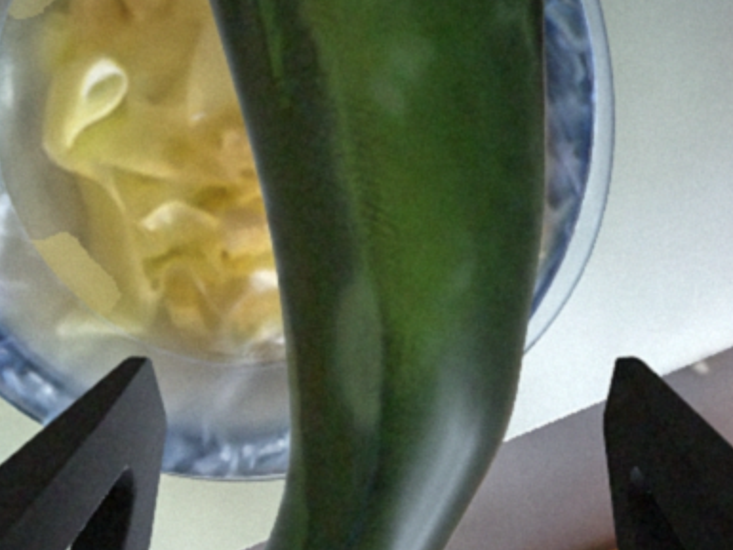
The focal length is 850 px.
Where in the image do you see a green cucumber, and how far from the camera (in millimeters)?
[364, 181], 124 millimeters

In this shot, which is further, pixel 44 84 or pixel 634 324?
pixel 634 324

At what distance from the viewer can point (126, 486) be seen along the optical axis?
111 mm

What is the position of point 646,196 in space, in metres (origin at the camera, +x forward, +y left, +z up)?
(0.299, -0.101, 0.028)

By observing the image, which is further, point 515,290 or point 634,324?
point 634,324

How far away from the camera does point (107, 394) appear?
0.343 ft

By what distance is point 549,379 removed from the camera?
312mm

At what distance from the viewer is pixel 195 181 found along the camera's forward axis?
249 mm

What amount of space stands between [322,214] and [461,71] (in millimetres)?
29

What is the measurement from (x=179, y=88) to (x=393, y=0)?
13.7cm

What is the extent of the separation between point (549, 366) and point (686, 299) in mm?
56

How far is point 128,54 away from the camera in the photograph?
246mm

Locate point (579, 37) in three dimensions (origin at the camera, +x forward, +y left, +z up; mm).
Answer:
(230, -59, 65)

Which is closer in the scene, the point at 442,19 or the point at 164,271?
the point at 442,19

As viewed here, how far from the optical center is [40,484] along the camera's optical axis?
8.6 cm

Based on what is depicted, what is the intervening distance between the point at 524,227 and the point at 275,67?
0.047 m

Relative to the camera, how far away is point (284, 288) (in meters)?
0.138

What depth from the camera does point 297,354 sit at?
0.451ft
